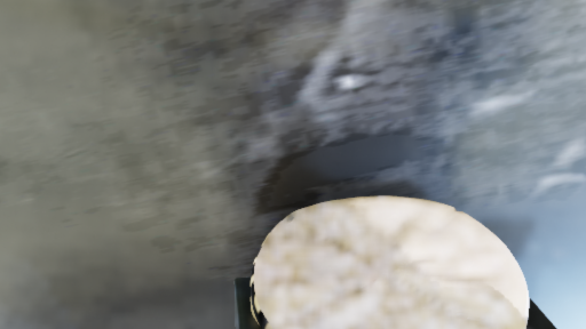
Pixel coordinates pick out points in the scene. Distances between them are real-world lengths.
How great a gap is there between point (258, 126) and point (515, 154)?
0.188 feet

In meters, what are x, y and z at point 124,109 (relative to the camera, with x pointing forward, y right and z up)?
(0.159, -0.034, 0.011)

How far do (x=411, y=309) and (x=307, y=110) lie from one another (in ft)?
0.15

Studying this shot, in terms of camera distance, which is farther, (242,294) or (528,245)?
(528,245)

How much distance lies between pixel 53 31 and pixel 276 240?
5.7 centimetres

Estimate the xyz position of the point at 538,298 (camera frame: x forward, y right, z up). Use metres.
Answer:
(0.210, 0.064, -0.035)

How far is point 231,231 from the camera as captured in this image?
0.18m

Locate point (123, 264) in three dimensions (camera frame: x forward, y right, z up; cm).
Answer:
(18.8, -4.0, -2.4)

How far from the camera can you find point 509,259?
0.15m

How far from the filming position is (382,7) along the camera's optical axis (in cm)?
15.0

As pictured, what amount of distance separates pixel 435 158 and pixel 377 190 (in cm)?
1.5

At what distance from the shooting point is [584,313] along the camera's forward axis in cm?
21.6

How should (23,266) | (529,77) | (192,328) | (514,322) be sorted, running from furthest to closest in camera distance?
(192,328) → (23,266) → (529,77) → (514,322)

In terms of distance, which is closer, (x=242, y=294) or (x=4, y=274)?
(x=242, y=294)

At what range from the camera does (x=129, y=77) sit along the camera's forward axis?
15.5 cm

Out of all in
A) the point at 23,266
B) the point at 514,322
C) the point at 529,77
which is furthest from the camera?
the point at 23,266

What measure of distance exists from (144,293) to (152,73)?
0.06m

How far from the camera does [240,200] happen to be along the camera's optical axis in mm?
178

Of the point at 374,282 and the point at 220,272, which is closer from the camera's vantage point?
the point at 374,282

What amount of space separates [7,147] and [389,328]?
3.35 inches

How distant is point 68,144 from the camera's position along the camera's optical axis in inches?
6.44

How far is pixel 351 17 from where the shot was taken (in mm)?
151

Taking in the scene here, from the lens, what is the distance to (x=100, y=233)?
0.18m
